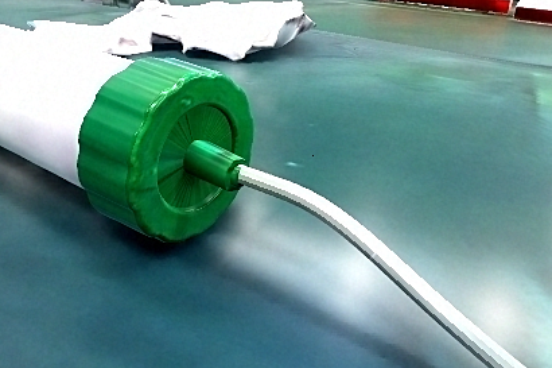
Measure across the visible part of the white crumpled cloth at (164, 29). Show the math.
Physical size ≈ 19.9 cm
Edges: (32, 28), (305, 31)
Size in the image = √((305 − 32)² + (31 − 28)²) = 273 px
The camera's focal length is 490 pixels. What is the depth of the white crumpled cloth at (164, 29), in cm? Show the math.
Distance from the camera = focal length × physical size / size in the image = 490 × 19.9 / 273 = 35.7 cm
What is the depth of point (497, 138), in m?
0.234
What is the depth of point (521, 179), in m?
0.191
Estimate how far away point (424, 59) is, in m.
0.397
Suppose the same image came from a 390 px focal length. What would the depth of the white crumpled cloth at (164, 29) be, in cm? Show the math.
Distance from the camera = focal length × physical size / size in the image = 390 × 19.9 / 273 = 28.4 cm
